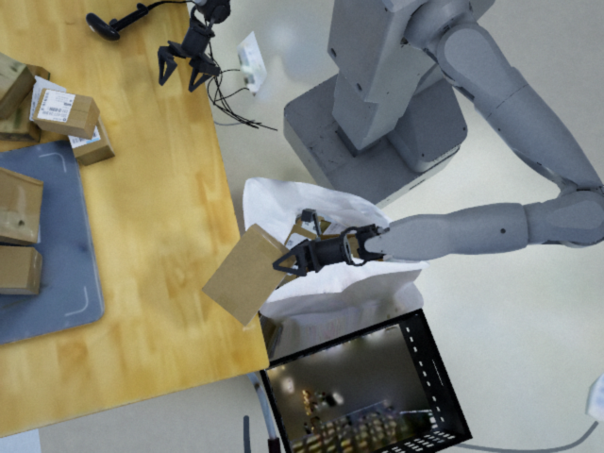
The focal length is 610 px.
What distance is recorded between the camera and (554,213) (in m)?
1.226

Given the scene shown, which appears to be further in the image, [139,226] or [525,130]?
[139,226]

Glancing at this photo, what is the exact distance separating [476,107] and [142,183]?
0.888 m

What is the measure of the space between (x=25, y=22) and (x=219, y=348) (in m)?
1.093

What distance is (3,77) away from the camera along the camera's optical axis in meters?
1.560

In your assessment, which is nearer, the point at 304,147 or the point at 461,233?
the point at 461,233

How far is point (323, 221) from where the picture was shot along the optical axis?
1.970 m

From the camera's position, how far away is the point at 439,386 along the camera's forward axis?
171.7cm

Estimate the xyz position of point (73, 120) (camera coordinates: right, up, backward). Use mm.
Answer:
(-574, 266, -1541)

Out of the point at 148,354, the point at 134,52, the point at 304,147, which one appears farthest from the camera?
the point at 304,147

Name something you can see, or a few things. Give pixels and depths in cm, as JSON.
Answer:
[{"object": "black handheld barcode scanner", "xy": [111, 36], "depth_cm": 171.6}, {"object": "brown parcel", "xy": [240, 292], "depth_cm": 137.7}]

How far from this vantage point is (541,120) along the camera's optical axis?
1254 millimetres

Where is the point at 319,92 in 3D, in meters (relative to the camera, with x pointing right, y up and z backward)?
(0.065, 0.499, -2.296)

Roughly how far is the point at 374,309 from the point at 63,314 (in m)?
0.874

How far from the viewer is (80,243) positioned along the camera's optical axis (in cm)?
160.2

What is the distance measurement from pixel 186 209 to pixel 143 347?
37.8 cm

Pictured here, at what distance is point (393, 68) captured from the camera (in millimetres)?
1535

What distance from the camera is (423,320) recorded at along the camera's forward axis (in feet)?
5.496
